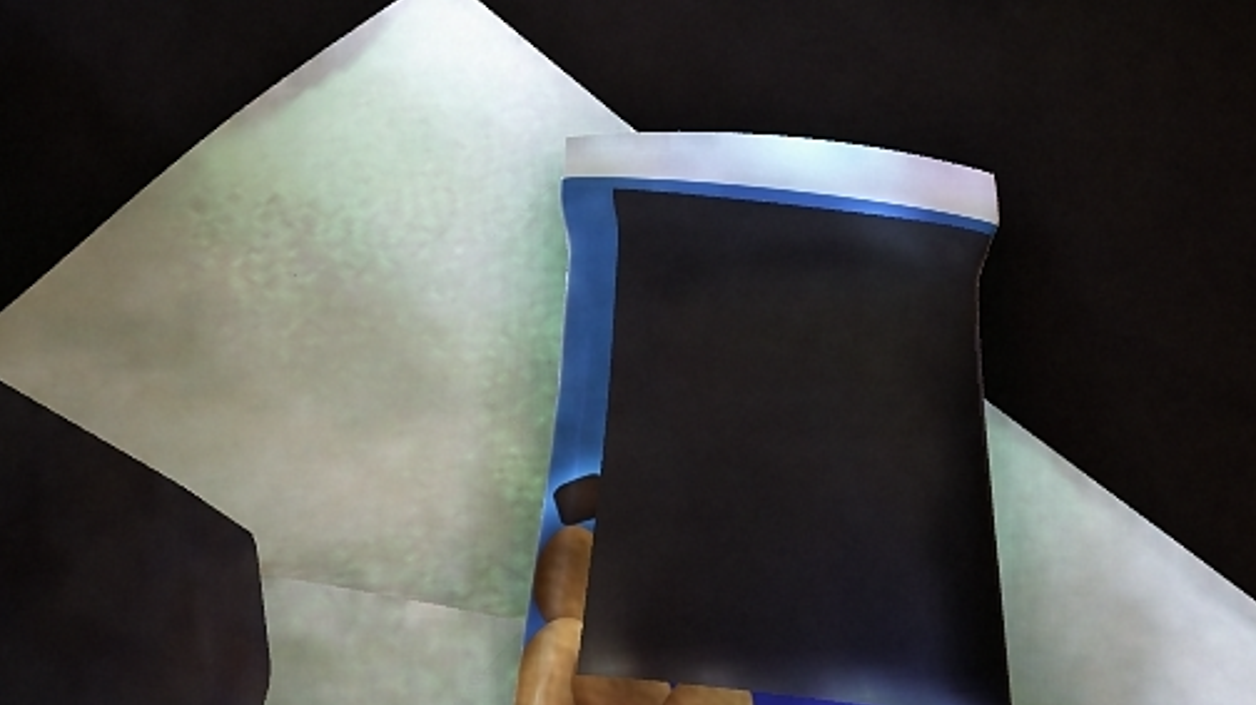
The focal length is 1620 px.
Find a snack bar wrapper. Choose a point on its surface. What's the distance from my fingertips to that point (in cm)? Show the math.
Where the fingertips would meet: pixel (802, 598), depth ~ 10.6 cm
Snack bar wrapper: pixel (758, 643), depth ~ 14.4 cm
Forward = object depth - fingertip depth = 14.4 - 10.6 = 3.8 cm
Right of the fingertips ~ 0.1 cm
Down from the fingertips ~ 1.0 cm
Distance = sqrt(forward**2 + right**2 + down**2) = sqrt(3.8**2 + 0.1**2 + 1.0**2) = 3.9 cm
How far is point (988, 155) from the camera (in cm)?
20.3
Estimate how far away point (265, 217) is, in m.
0.195
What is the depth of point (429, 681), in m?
0.152
